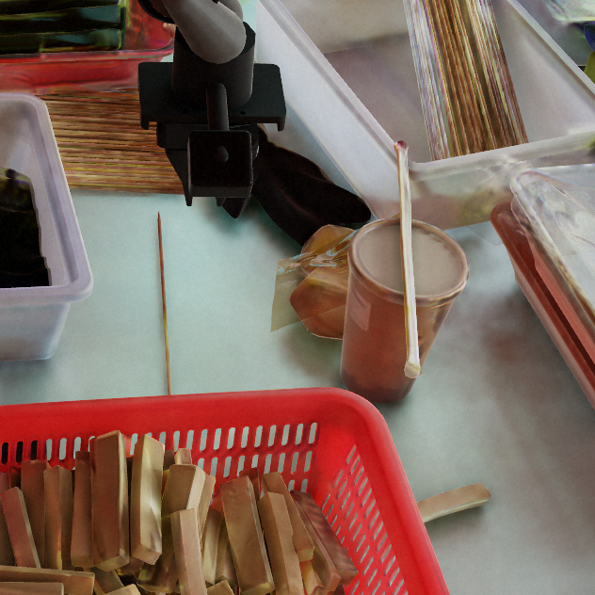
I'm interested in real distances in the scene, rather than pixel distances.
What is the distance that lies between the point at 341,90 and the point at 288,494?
0.440 m

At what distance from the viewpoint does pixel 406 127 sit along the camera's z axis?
5.998 feet

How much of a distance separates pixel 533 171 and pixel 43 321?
43.3 cm

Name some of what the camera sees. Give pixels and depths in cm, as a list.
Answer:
- red plastic basket [345,430]: 140.5 cm
- rectangular strip [240,521]: 135.5 cm

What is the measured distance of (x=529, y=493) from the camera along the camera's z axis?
151.2 cm

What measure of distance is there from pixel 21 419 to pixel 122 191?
401mm

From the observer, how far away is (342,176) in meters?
1.762

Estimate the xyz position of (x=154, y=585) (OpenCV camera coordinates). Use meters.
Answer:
(-0.092, 0.186, 1.284)

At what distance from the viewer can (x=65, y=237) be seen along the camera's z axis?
1.507 meters

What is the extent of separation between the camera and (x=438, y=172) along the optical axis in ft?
5.359

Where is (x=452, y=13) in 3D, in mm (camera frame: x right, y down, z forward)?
(142, -260, 1815)

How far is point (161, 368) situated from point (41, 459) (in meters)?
0.223

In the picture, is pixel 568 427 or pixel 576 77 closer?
pixel 568 427

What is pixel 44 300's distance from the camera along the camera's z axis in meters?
1.452

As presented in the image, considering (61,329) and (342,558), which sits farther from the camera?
(61,329)

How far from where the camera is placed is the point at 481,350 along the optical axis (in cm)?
162.3

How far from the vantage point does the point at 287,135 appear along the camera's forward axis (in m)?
1.793

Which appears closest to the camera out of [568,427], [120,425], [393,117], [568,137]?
[120,425]
